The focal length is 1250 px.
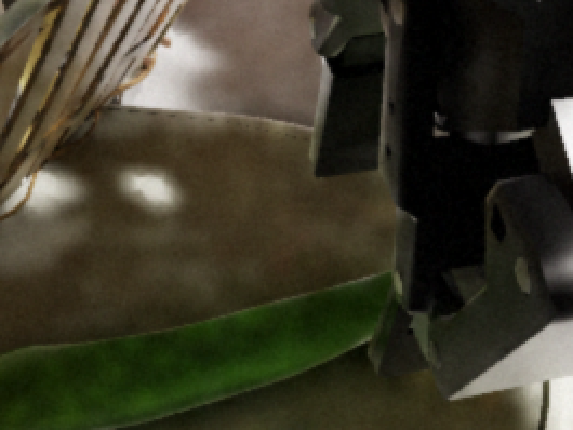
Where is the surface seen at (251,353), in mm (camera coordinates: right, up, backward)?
(-7, -30, -274)

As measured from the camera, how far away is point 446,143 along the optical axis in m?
0.216

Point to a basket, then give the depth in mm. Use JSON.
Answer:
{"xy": [104, 39], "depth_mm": 288}

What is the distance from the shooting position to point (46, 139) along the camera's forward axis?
30.2 cm

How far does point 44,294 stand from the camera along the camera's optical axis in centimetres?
29.9

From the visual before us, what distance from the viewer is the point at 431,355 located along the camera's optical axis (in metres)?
0.215

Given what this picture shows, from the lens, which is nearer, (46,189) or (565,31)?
(565,31)

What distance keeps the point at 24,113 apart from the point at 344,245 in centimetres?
8.4

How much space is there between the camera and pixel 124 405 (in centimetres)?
27.1

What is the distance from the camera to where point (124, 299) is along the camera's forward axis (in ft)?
0.978

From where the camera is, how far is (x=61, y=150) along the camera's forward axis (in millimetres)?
324

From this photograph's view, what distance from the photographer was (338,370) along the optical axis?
0.286m

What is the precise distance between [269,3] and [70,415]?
0.497ft

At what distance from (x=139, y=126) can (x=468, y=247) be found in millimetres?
136

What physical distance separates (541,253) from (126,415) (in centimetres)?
13.3

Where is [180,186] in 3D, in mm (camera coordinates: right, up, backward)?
(-27, 7, -318)

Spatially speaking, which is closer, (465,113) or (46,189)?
(465,113)
